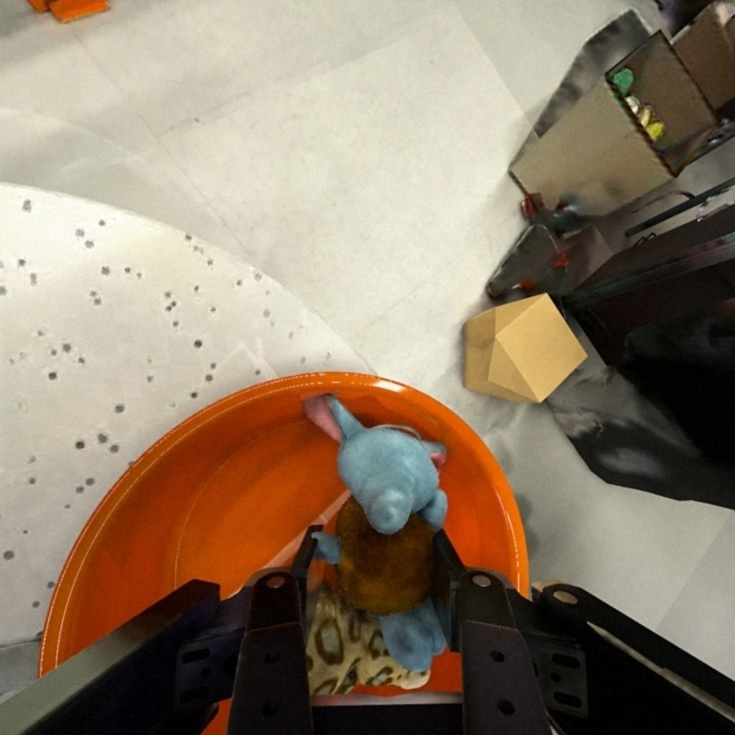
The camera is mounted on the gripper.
How far away does the plush toy at (388, 544) sit from the point where this was shot? Answer in a sentence. From the viewpoint of this photo, the plush toy at (388, 544) is 11 cm away.
Of the tan faceted block at (523, 370) and the open carton at (575, 153), which has the smaller depth? Answer in a sentence. Between the tan faceted block at (523, 370) and the open carton at (575, 153), the lens is nearest to the tan faceted block.
Depth to the point at (453, 397), please. Answer in a sentence. From where the picture was taken, the point at (453, 397) is about 80 cm away.
depth from camera for the point at (285, 302)
Answer in a sentence. In this image, the depth of the point at (285, 302) is roughly 15 cm.
Find the depth of the point at (611, 678). Answer in a sentence. Looking through the camera, the point at (611, 678) is about 6 cm away.
How much extra distance from the camera does the point at (721, 176) have compared with the point at (549, 550)? Answer in a sentence. Along the viewing axis, the point at (721, 176) lies beyond the point at (549, 550) by 34 cm.
Kindly provide the distance between the plush toy at (388, 544) and the point at (698, 166). Answer in a sentence. The actual distance between the plush toy at (388, 544) and the point at (698, 166) is close to 180 cm.
